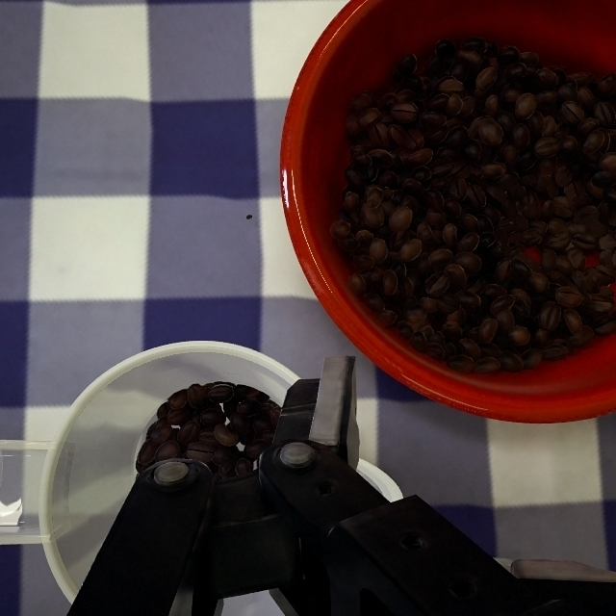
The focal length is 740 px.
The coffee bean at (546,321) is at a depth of 263 mm.
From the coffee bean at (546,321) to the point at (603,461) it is 66 mm.
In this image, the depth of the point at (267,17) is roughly 302 mm.
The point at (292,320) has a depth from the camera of 288 mm.
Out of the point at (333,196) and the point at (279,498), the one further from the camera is the point at (333,196).
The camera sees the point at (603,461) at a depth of 286 mm.
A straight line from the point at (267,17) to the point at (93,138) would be 85 mm long.
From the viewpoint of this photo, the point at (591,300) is 269 mm away.
